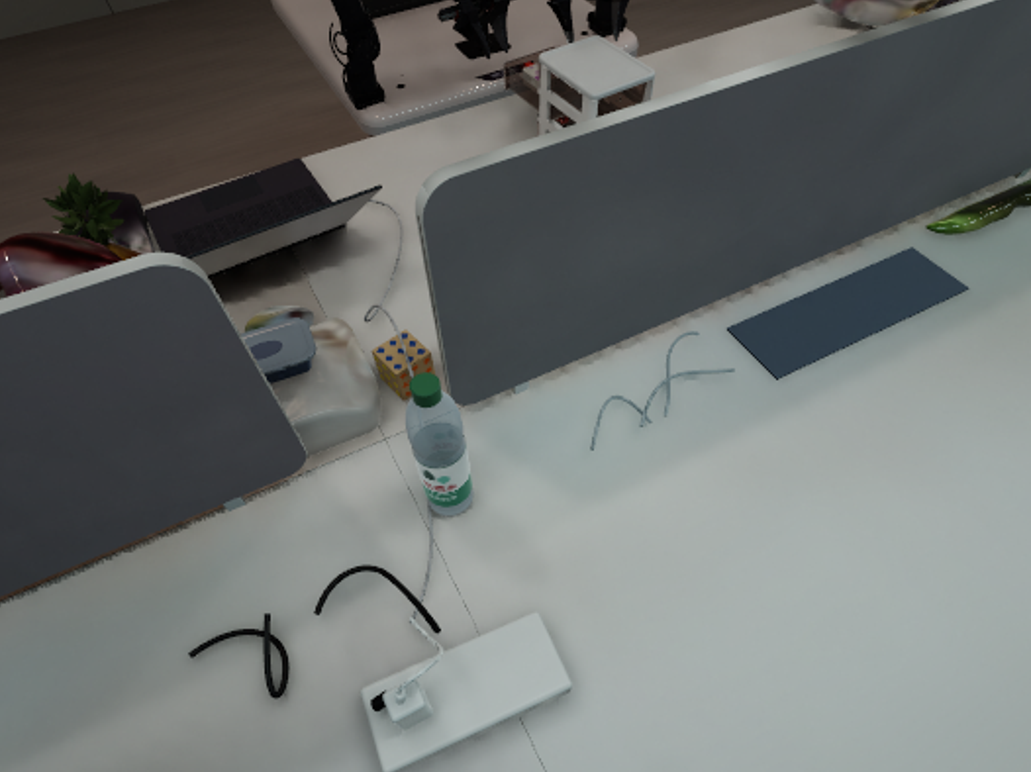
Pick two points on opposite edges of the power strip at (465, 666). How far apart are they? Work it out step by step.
Real size ≈ 19.6 cm
Edge pixels: (366, 713), (546, 628)
Size in pixels = sqrt((546 - 366)^2 + (713 - 628)^2) = 199 px
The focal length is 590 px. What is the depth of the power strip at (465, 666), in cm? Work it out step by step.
Depth = focal length * real size / size in pixels = 590 * 19.6 / 199 = 58.1 cm
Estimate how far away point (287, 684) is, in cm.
61.9
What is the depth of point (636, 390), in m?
0.813
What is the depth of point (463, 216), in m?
0.544
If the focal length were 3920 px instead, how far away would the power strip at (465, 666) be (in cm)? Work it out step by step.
Depth = focal length * real size / size in pixels = 3920 * 19.6 / 199 = 386.1 cm
